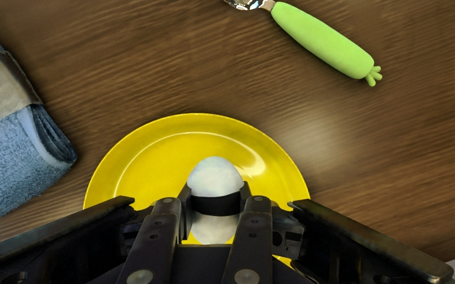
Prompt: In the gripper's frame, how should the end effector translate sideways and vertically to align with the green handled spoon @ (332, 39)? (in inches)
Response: right: 3.3 in, up: 4.2 in

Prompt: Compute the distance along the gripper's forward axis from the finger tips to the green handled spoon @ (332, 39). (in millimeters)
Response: 31 mm

